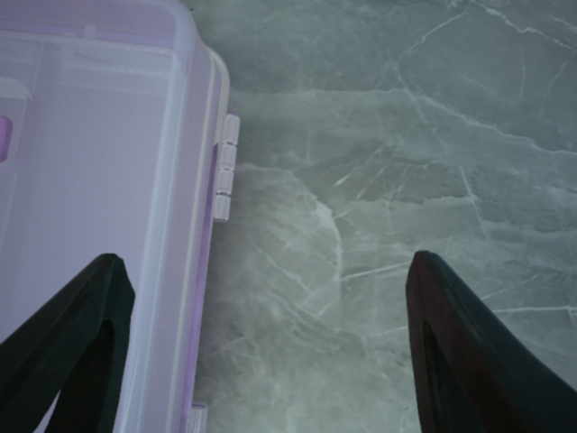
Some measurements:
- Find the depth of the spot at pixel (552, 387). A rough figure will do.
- 0.06 metres
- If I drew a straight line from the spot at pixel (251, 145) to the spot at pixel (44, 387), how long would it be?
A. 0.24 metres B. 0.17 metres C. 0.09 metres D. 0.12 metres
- A
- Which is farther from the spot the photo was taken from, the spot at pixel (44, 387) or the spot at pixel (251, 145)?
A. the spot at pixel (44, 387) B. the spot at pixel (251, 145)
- B
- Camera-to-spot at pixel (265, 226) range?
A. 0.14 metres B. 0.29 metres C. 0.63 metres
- B
